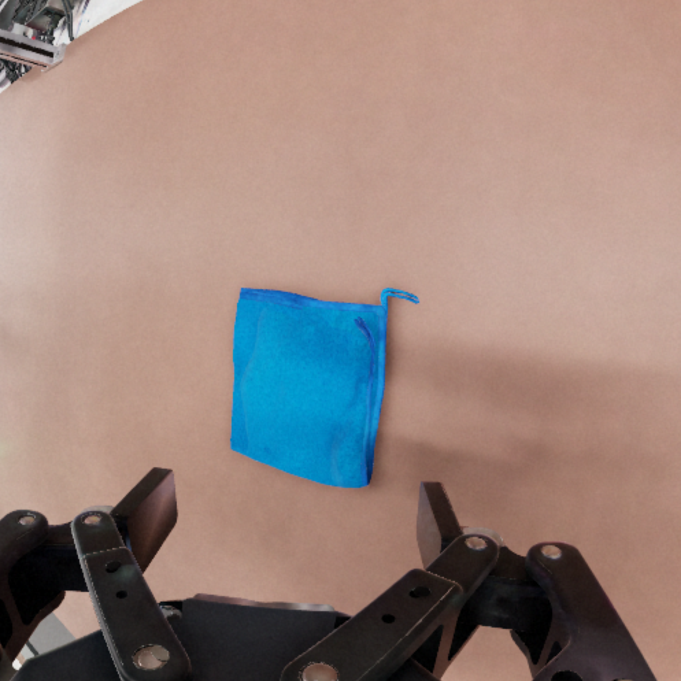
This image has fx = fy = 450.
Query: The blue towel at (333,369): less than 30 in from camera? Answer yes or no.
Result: Yes.
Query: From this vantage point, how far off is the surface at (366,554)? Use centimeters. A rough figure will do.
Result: Close to 36 cm.
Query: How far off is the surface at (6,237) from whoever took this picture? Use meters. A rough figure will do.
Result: I'd estimate 0.71 m.
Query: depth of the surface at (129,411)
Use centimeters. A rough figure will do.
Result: About 51 cm.
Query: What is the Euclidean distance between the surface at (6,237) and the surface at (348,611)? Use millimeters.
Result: My estimate is 882 mm.
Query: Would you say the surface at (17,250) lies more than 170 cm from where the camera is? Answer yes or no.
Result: No.
